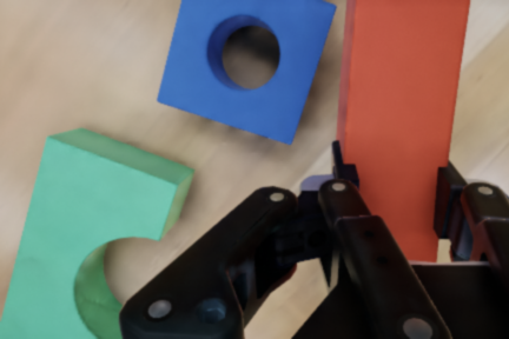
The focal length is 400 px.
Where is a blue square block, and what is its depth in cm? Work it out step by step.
Position in the image: (202, 42)
Edge pixels: (174, 30), (314, 75)
Size in pixels = sqrt((314 - 174)**2 + (75 - 30)**2) = 147 px
True size ~ 7.5 cm
Distance from the camera = focal length * true size / size in pixels = 400 * 7.5 / 147 = 20.4 cm
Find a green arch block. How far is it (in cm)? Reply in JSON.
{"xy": [70, 213], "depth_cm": 22.6}
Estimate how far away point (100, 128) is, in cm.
25.2
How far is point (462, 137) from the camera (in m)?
0.253
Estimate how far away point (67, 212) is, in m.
0.225
